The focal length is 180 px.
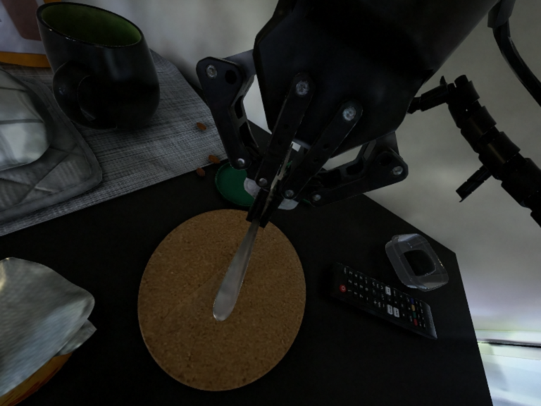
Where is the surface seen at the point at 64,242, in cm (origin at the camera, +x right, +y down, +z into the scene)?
(-20.4, 3.9, 18.2)

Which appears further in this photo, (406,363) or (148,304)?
(406,363)

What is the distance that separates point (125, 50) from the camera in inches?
7.69

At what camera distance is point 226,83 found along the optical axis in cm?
9.2

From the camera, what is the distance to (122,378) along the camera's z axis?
0.15 m

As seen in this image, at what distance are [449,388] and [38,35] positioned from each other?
73.0 centimetres

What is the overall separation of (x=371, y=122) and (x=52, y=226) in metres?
0.29

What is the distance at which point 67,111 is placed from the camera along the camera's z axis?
187 millimetres

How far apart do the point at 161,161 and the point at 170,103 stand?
13.7 centimetres

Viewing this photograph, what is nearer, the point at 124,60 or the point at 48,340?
the point at 48,340

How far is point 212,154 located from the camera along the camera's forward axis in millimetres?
304

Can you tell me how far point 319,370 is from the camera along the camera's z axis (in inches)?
7.94

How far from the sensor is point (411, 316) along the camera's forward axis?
0.821 feet

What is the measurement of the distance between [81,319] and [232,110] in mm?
164

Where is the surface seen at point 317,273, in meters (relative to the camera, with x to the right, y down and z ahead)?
(0.067, 0.101, 0.261)

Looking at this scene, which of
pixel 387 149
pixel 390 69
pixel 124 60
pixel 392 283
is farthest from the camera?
pixel 392 283

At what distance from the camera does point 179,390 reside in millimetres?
158
